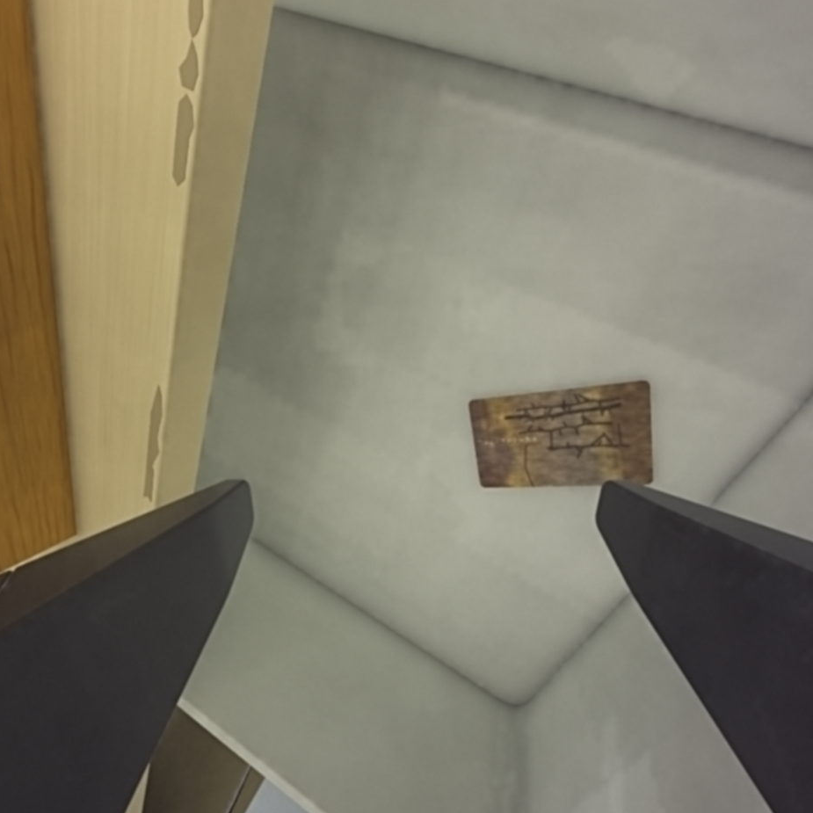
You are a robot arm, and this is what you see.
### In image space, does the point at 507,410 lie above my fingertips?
yes

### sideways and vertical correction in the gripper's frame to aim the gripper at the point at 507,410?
right by 5.6 cm; down by 1.8 cm

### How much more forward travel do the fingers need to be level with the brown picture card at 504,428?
12.2 cm

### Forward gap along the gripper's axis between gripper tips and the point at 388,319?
15.0 cm

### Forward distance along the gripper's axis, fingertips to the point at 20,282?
3.8 cm

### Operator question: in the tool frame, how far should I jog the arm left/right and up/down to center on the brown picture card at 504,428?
right by 5.6 cm; down by 2.9 cm

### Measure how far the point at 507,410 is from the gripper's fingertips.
13.6 cm

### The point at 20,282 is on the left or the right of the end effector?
left

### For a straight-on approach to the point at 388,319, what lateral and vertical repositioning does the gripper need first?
left by 0.9 cm; up by 2.8 cm

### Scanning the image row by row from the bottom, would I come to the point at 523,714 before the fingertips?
yes

